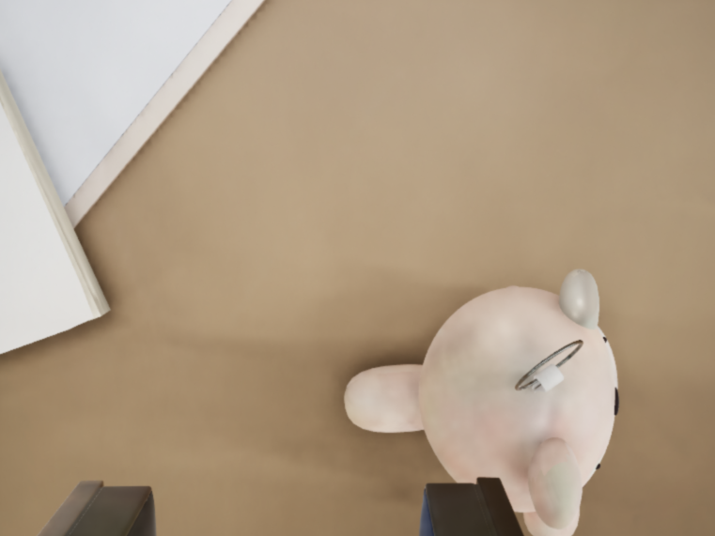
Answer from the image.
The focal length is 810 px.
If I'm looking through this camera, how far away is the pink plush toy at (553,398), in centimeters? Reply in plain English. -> 25 centimeters from the camera.
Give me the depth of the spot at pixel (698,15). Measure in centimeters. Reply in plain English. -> The depth is 32 centimeters.
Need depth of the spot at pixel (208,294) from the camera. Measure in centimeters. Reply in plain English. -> 33 centimeters from the camera.
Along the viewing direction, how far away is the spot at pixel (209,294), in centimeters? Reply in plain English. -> The depth is 33 centimeters.
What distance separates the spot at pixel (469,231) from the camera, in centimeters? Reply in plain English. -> Close to 33 centimeters.
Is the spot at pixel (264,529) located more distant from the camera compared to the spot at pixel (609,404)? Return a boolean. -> true
